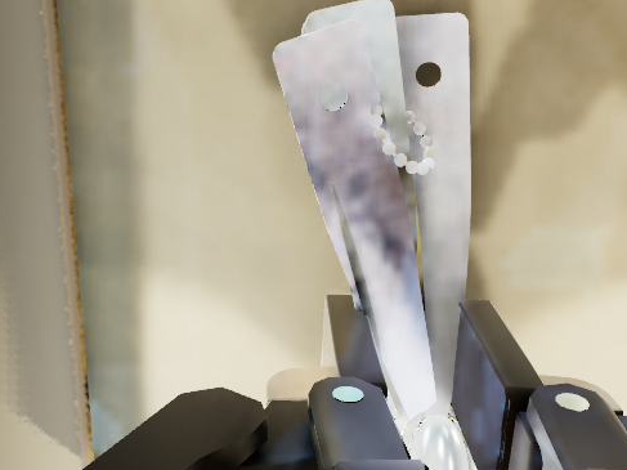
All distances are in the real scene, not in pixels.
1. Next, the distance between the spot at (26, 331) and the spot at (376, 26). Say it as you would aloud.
nine centimetres
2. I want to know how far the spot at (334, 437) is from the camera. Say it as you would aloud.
eleven centimetres
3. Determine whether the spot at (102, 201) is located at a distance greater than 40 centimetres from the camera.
no
